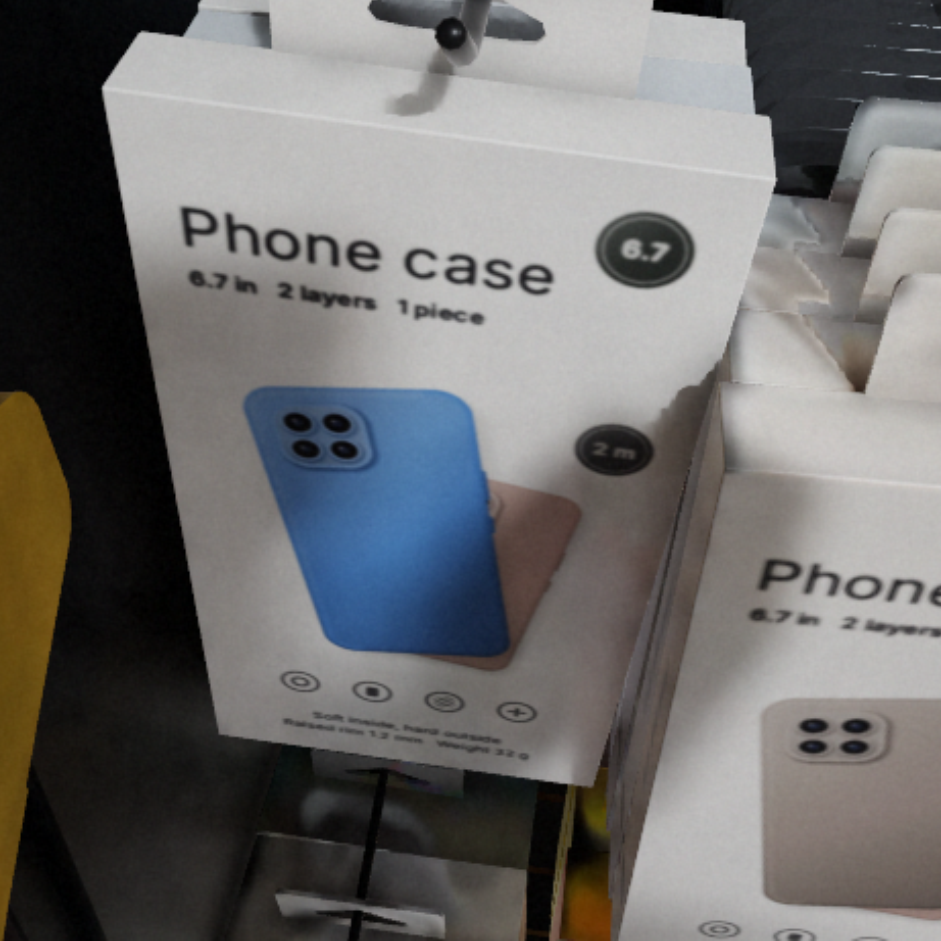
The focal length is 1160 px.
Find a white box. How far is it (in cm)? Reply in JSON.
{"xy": [345, 305], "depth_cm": 17.0}
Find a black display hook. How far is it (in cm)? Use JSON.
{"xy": [456, 43], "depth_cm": 12.2}
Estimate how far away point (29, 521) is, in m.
0.08
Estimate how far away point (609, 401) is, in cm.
17.8
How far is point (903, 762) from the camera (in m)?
0.19
